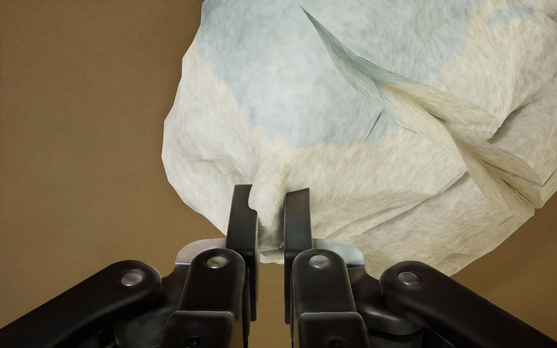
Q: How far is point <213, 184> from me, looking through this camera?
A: 195 millimeters
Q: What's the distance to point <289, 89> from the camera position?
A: 162 millimeters
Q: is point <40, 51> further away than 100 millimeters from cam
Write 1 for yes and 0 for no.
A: 1
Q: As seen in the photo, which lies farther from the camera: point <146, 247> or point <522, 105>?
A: point <146, 247>
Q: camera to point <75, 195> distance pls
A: 271 millimeters
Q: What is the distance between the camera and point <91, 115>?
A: 255 millimeters
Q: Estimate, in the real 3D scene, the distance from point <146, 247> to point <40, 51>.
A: 106 millimeters
